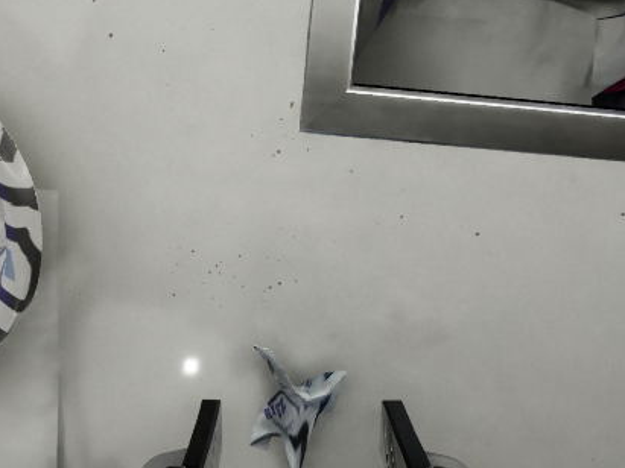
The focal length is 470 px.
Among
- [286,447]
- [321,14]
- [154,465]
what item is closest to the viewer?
[154,465]

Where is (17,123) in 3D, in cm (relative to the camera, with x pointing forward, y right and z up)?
(16.9, -11.2, 4.2)

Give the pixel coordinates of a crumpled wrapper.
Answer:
(289, 403)

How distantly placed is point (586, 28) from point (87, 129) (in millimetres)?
342

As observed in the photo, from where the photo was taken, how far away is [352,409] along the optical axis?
20.2cm

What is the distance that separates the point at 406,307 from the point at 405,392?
3.8cm

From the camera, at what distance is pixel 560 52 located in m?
0.337

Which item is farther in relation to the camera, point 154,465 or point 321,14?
point 321,14

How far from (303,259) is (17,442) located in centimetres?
14.5

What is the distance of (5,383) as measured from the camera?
18.9cm

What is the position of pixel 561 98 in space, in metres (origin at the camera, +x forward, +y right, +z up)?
(0.343, 0.179, 0.098)

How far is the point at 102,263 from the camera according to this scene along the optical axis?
0.598ft

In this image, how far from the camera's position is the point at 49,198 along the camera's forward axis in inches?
6.86

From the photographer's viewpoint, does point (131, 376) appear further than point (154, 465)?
Yes

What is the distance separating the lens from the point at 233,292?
0.617ft

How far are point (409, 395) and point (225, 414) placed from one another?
0.079 meters

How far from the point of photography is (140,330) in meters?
0.189

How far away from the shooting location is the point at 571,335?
0.201 m
